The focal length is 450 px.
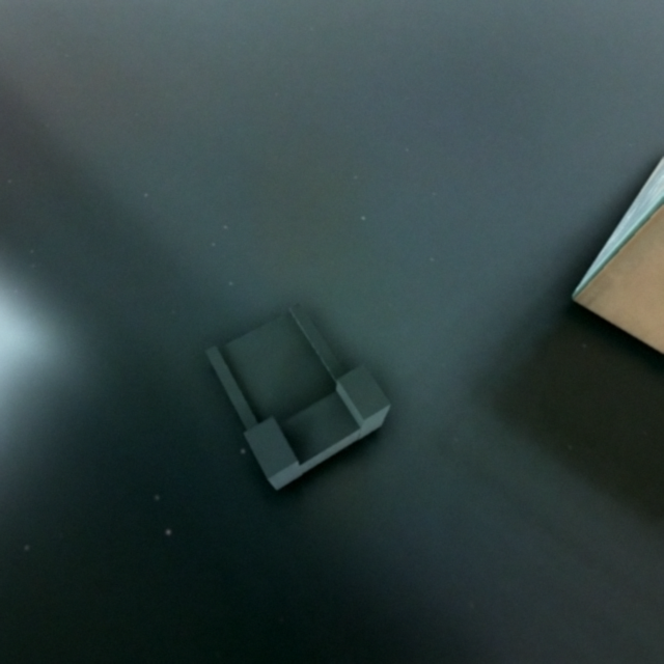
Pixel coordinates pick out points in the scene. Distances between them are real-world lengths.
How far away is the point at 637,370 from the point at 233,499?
0.13 m

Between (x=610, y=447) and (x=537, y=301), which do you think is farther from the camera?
(x=537, y=301)

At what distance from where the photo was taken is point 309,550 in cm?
11.7

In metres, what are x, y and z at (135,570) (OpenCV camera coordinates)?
(-0.050, 0.061, 0.114)

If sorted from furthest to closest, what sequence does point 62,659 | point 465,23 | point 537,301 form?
point 465,23 → point 537,301 → point 62,659

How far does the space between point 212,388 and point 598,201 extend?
0.16 meters

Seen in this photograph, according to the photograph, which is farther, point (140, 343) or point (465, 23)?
point (465, 23)

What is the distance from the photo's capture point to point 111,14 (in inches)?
8.53

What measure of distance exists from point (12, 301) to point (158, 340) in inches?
2.04

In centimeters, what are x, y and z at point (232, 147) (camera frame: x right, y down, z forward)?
(-4.0, -7.4, 17.9)

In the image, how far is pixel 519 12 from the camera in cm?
22.2

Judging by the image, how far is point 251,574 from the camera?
114mm

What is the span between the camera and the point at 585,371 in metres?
0.14

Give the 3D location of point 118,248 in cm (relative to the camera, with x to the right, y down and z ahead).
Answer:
(-7.5, -2.9, 15.7)

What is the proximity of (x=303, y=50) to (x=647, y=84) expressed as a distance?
0.15 m

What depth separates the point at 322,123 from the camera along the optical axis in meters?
0.19

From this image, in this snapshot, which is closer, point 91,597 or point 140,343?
point 91,597

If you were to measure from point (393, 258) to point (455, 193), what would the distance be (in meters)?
0.04

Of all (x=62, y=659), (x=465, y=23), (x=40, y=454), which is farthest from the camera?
(x=465, y=23)

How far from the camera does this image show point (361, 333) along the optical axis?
144mm

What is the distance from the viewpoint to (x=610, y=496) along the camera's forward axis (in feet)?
0.41

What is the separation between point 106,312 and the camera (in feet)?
0.48

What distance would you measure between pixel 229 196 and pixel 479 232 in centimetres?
9.3
